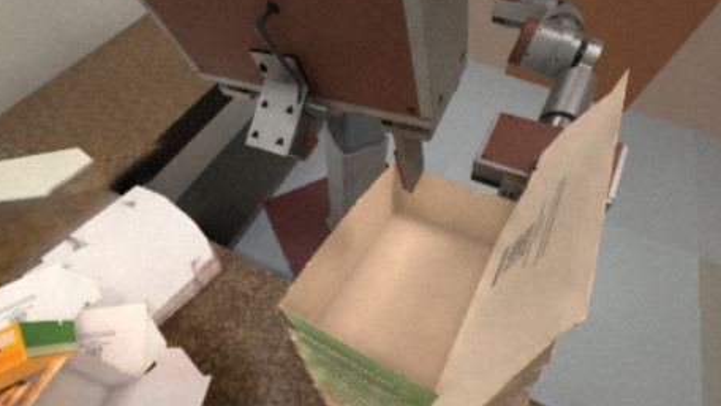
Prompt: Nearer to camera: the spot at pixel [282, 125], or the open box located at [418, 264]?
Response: spot at pixel [282, 125]

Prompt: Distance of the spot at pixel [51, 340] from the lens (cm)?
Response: 58.3

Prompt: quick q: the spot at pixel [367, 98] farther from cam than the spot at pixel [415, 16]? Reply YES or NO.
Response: YES

